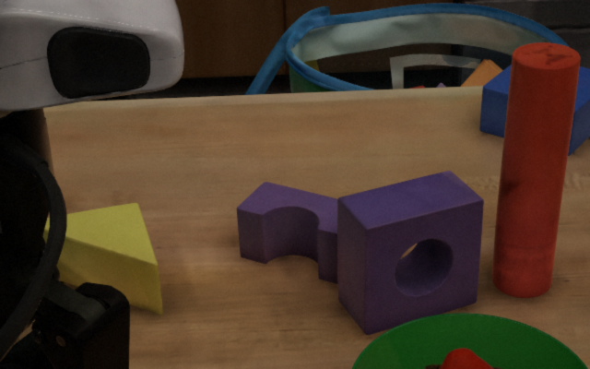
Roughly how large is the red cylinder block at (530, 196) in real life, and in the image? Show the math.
True span ≈ 15.8 cm
Edge pixels: (519, 297), (547, 42)
Span in pixels = √((547 - 519)² + (297 - 42)²) = 257 px
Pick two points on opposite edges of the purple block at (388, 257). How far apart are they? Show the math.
True span ≈ 8.7 cm
Edge pixels: (337, 270), (481, 234)
Span in pixels = √((481 - 337)² + (270 - 234)²) = 148 px
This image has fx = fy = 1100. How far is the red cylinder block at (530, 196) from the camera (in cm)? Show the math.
Distance = focal length · true span / span in pixels = 1100 · 15.8 / 257 = 67.6 cm
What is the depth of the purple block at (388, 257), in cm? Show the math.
Distance = focal length · true span / span in pixels = 1100 · 8.7 / 148 = 64.7 cm
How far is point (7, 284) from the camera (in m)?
0.38
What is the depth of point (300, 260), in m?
0.71
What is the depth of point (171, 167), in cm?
82.6
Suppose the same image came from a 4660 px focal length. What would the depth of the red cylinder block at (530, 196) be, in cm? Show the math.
Distance = focal length · true span / span in pixels = 4660 · 15.8 / 257 = 286.5 cm
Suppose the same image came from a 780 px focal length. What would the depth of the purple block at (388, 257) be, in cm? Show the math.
Distance = focal length · true span / span in pixels = 780 · 8.7 / 148 = 45.9 cm
